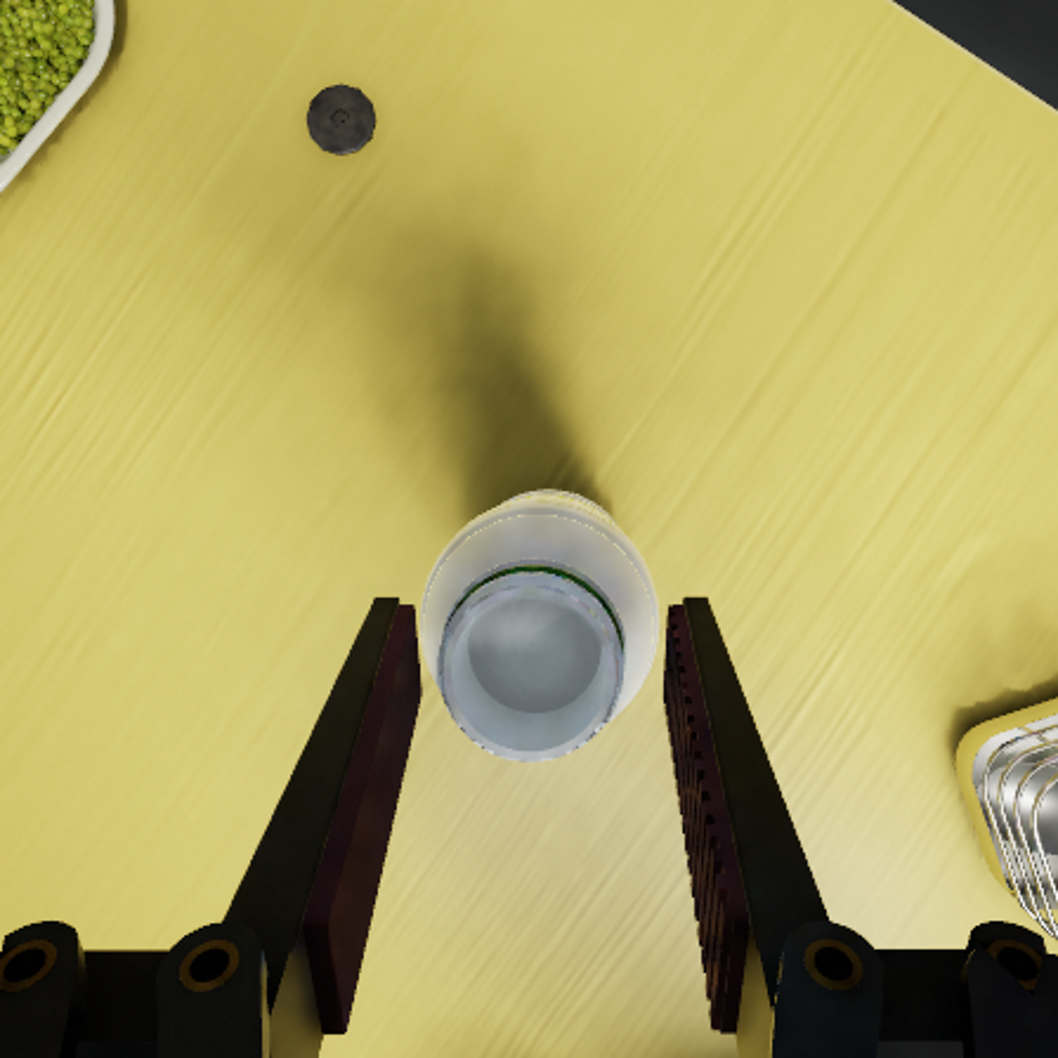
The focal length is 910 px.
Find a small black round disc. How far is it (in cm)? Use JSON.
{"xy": [353, 116], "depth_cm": 35.3}
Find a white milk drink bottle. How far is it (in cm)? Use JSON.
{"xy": [501, 634], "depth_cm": 19.5}
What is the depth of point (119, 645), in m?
0.358
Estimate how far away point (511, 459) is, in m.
0.357
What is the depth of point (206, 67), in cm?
35.5
